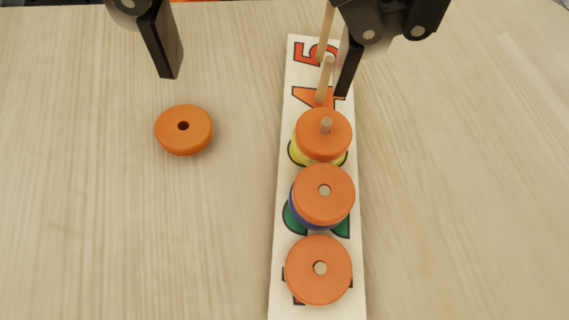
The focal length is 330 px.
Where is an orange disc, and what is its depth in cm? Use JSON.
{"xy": [331, 286], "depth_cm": 17.2}
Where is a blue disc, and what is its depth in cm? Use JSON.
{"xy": [312, 227], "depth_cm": 18.9}
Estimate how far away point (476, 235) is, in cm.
22.5
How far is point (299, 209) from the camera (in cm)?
18.2
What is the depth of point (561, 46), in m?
0.343
